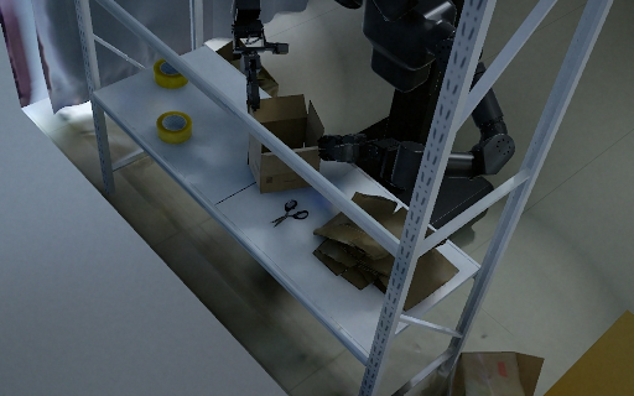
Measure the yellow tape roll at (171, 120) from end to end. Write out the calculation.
Real size ≈ 11.8 cm
Opposite edges: (156, 128), (191, 128)
Size in the image = 191 − 156 = 35 px
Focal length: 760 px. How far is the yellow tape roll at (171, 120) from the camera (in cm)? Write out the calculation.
Depth = focal length × real size ÷ size in the image = 760 × 11.8 ÷ 35 = 256.2 cm
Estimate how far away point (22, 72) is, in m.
3.274
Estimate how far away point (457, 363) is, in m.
2.452
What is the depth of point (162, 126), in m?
2.534
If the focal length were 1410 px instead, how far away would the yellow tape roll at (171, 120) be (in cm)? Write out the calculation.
Depth = focal length × real size ÷ size in the image = 1410 × 11.8 ÷ 35 = 475.4 cm
